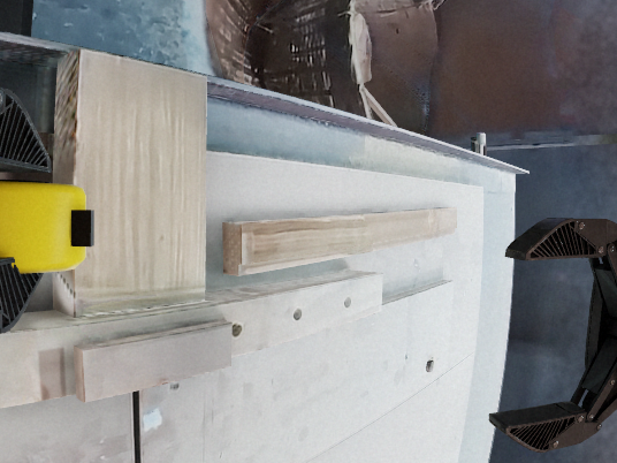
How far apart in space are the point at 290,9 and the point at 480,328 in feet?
3.338

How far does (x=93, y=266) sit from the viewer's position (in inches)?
9.41

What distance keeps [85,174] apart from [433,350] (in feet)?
1.703

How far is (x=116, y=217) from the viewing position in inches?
9.81

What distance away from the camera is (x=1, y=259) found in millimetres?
137

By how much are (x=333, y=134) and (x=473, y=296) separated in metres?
0.459

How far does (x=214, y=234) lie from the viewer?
342mm

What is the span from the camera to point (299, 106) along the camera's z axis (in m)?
0.401

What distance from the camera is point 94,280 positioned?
24.0cm

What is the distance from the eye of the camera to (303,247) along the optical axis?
393mm

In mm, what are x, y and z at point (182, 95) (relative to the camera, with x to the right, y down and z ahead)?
(-73, -81, 281)

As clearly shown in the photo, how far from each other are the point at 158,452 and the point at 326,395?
18.3 cm

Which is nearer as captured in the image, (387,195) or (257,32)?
(387,195)

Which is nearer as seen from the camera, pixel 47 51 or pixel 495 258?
pixel 47 51

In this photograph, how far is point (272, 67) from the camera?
1.416 metres

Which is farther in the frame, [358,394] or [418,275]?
[418,275]

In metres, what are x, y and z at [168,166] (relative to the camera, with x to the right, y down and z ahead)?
(-0.079, -0.037, 0.276)
